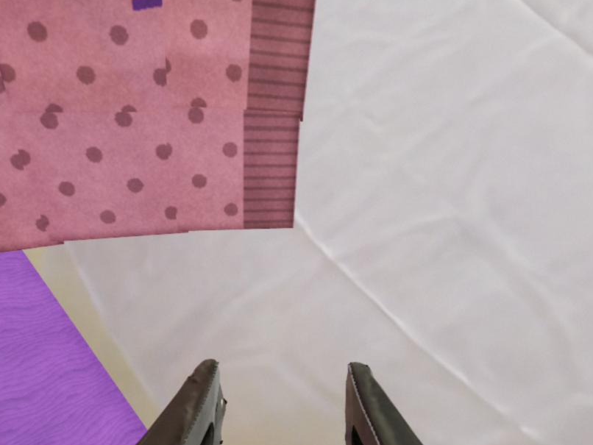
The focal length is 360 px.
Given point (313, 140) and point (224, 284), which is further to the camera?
point (224, 284)

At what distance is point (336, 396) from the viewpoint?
30.8cm

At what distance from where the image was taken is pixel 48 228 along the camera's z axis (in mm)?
195

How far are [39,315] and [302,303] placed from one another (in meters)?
0.263

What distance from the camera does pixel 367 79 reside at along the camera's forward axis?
30.5cm

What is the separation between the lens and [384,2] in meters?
0.305

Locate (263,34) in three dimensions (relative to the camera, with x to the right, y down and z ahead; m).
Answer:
(-0.017, -0.095, 0.183)

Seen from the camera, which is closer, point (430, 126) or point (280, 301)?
point (430, 126)

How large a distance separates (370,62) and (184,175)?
7.66 inches

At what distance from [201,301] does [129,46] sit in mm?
248

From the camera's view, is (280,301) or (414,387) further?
(280,301)

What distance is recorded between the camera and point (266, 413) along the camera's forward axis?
13.05 inches

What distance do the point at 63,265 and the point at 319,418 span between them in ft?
1.079

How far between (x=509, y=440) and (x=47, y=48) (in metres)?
0.385

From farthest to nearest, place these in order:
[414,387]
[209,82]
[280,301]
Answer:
[280,301]
[414,387]
[209,82]

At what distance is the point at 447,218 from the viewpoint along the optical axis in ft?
0.944

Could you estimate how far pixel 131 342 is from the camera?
0.382m

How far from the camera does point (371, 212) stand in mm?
303

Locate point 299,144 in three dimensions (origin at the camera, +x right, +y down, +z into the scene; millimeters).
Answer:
(2, -69, 319)

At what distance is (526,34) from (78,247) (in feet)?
1.517

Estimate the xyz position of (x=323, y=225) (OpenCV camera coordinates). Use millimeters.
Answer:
(23, 3, 315)

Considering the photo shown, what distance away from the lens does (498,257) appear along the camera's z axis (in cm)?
27.7

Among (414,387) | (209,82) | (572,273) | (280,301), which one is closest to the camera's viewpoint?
(209,82)
